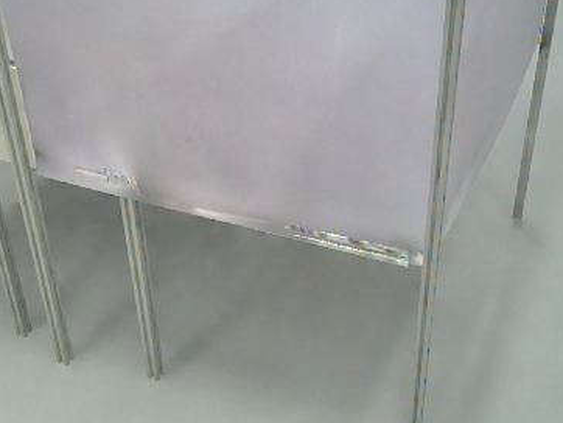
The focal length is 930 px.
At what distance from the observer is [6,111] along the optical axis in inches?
91.51

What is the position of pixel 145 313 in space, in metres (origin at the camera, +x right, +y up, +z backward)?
(-0.390, -0.292, -2.634)

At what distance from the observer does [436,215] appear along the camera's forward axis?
1.995 m

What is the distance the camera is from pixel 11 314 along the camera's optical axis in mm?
2913

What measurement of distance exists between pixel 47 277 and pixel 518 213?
1.717m

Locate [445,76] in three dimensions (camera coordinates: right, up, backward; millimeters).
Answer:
(312, 257, -1820)

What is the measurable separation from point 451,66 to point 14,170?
1.227m

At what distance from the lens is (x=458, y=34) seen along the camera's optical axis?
69.09 inches

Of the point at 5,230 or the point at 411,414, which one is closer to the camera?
the point at 411,414

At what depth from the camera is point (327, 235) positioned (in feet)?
7.144

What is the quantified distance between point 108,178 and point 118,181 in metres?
0.032

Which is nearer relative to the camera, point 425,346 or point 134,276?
point 425,346

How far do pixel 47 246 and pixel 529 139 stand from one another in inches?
65.72

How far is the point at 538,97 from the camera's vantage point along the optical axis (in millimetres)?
3134

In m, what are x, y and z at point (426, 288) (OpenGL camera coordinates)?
(0.326, -0.174, -2.125)

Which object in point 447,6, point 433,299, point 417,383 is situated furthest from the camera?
point 417,383

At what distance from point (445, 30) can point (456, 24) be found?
0.024 meters

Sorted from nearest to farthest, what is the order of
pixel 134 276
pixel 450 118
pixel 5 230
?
pixel 450 118 → pixel 134 276 → pixel 5 230

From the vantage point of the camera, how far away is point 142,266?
8.310 ft

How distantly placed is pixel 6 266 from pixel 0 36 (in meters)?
0.828

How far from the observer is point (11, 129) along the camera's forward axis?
2.356 meters

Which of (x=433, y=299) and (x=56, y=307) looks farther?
(x=56, y=307)

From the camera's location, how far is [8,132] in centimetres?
237.8
